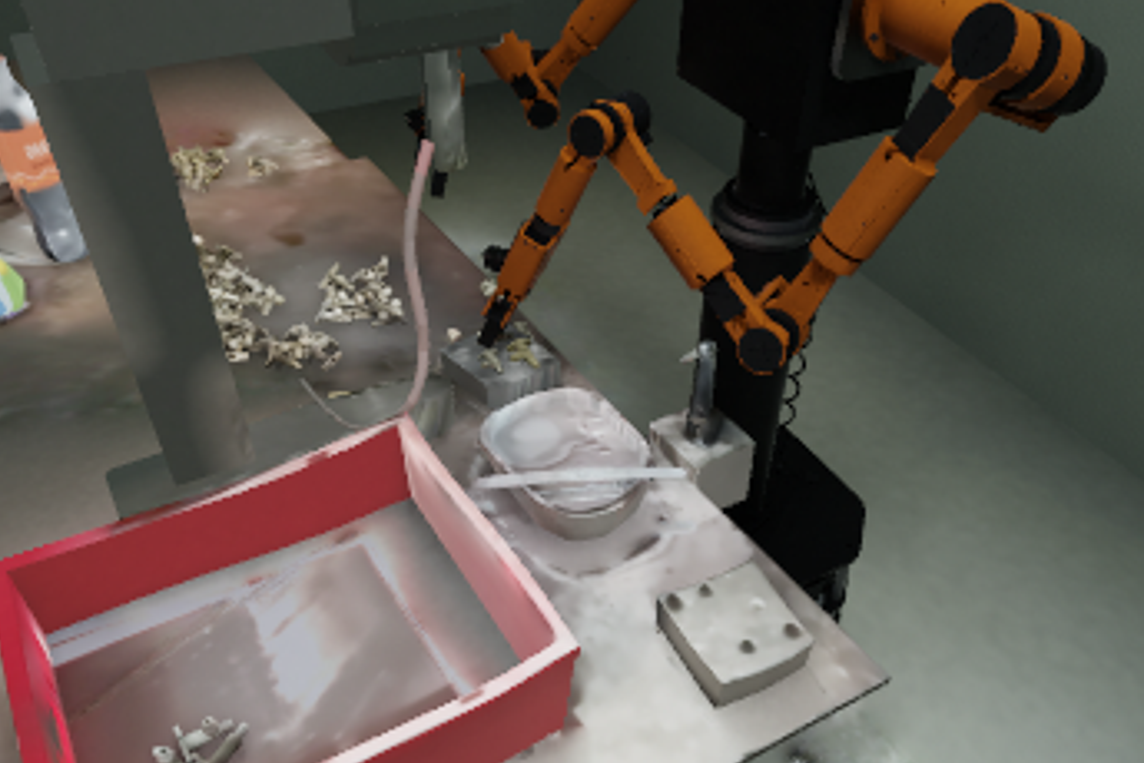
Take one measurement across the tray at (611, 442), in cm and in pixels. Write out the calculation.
Real span ~ 21.5 cm
Opposite edges: (478, 431), (639, 431)
Span in pixels = 639 - 478 = 161 px
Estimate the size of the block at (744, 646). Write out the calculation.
Real span ~ 14.4 cm
Opposite edges: (701, 580), (771, 686)
Span in pixels = sqrt((771 - 701)**2 + (686 - 580)**2) = 127 px
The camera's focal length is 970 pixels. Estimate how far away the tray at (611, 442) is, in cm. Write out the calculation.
Distance from the camera = focal length * real span / span in pixels = 970 * 21.5 / 161 = 129.5 cm
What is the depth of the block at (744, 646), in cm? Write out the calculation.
Distance from the camera = focal length * real span / span in pixels = 970 * 14.4 / 127 = 110.0 cm
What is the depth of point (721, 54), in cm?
127.8
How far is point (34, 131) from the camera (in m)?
1.536
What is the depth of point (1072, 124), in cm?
240.4
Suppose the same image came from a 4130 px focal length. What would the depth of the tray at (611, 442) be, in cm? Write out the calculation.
Distance from the camera = focal length * real span / span in pixels = 4130 * 21.5 / 161 = 551.5 cm
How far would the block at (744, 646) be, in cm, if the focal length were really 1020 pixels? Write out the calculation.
Distance from the camera = focal length * real span / span in pixels = 1020 * 14.4 / 127 = 115.7 cm
